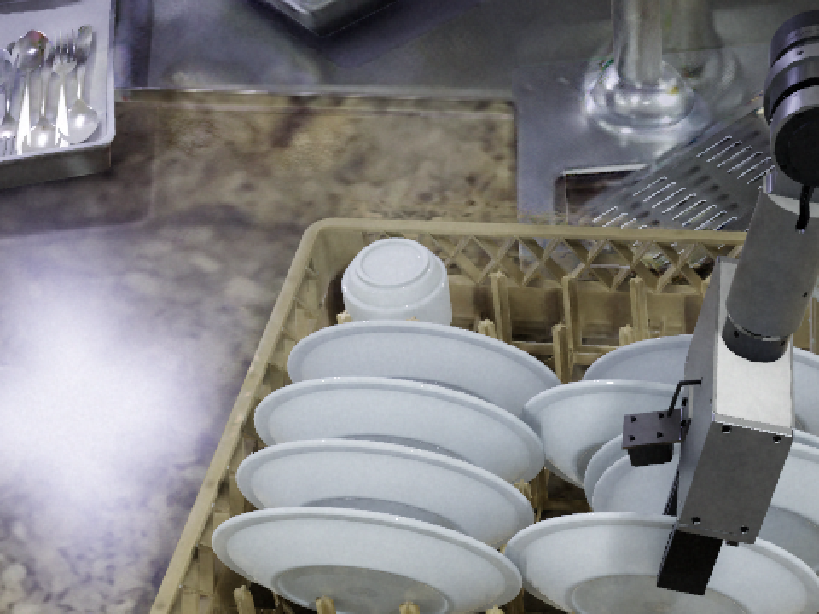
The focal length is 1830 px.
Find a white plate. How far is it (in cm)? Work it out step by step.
Pixel: (336, 543)
Endpoints: (211, 544), (521, 588)
Apparent size = √((521 - 211)² + (588 - 544)²) = 313 px
True size ≈ 20.3 cm
Distance from the camera = focal length · true size / apparent size = 1830 · 20.3 / 313 = 118.7 cm
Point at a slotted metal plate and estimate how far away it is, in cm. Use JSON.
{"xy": [732, 193], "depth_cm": 157.5}
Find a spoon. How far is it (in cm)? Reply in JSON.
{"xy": [86, 125], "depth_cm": 178.1}
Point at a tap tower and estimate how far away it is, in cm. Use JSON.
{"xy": [667, 99], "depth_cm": 166.0}
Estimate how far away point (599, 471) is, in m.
1.196
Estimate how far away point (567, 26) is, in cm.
183.1
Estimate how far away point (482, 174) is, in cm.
169.2
